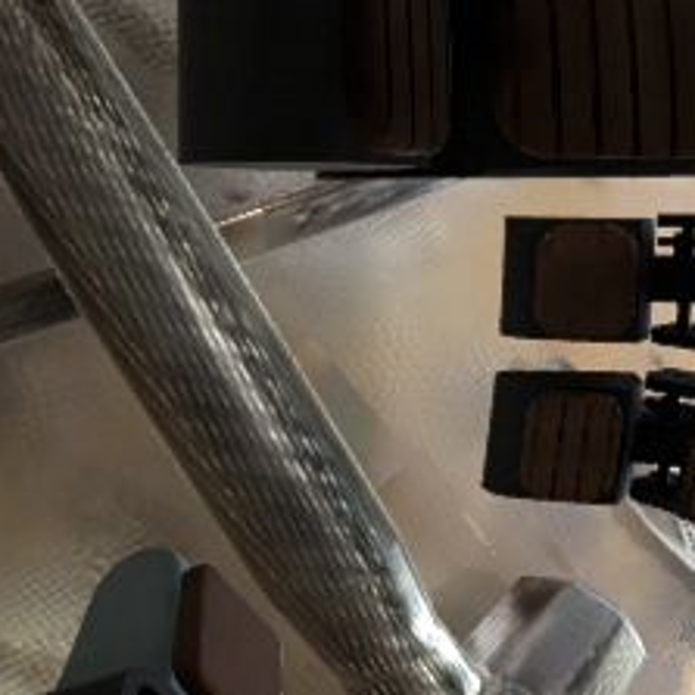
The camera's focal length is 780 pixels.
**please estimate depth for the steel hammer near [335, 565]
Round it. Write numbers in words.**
Thirteen centimetres

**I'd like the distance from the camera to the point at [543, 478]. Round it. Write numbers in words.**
Twelve centimetres

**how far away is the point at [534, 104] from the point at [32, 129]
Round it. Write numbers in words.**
Eight centimetres

